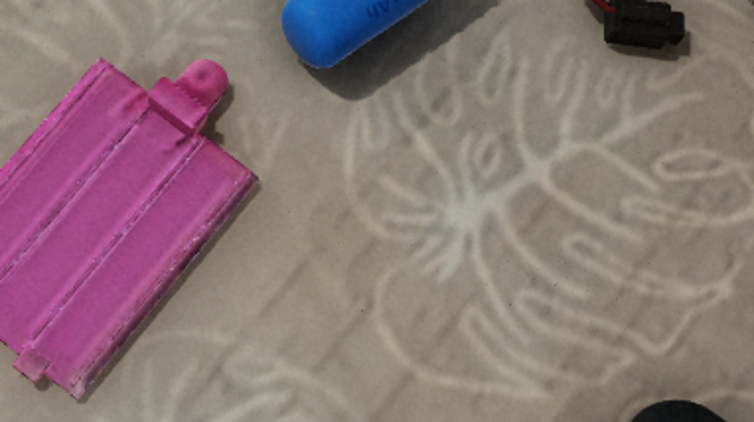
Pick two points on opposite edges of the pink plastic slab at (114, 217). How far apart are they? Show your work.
Actual size ≈ 3.7 cm
Endpoints: (24, 142), (181, 272)
Size in the image = √((181 − 24)² + (272 − 142)²) = 204 px
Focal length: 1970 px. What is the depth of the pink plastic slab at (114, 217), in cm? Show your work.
Distance = focal length × actual size ÷ size in the image = 1970 × 3.7 ÷ 204 = 35.7 cm
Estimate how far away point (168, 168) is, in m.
0.359
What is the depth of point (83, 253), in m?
0.352
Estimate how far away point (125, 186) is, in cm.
35.7
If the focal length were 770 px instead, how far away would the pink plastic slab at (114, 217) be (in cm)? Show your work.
Distance = focal length × actual size ÷ size in the image = 770 × 3.7 ÷ 204 = 14.0 cm
